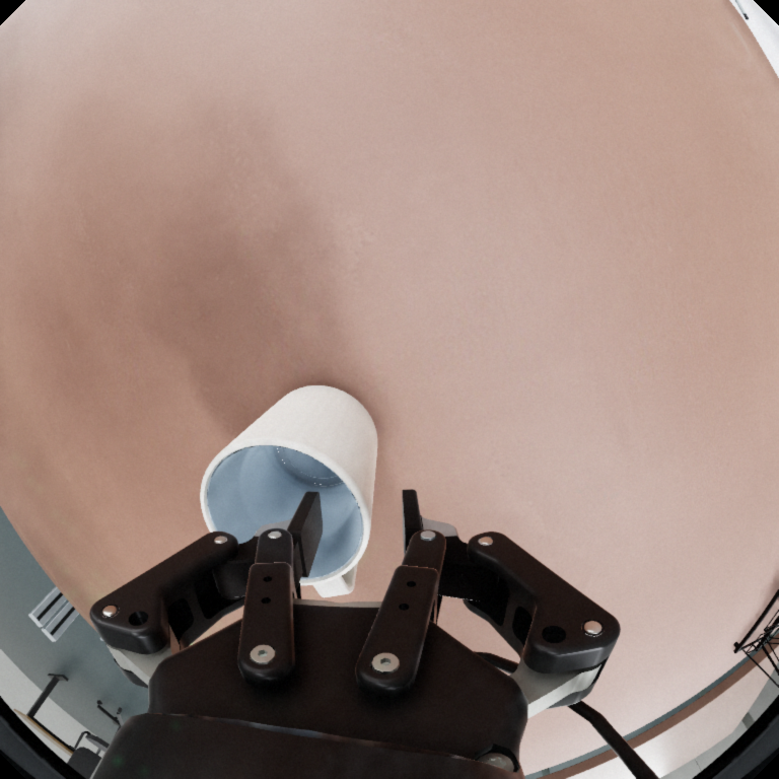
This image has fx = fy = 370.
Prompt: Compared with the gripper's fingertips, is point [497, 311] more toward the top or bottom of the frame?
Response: Top

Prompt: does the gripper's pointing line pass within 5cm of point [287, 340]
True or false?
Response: False

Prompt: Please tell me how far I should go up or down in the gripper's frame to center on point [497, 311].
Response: Up by 9.3cm

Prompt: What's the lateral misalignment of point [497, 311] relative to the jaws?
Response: Right by 8.3cm

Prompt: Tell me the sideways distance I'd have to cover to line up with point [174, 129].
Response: Left by 15.1cm

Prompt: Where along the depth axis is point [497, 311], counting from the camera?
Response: ~22.9cm

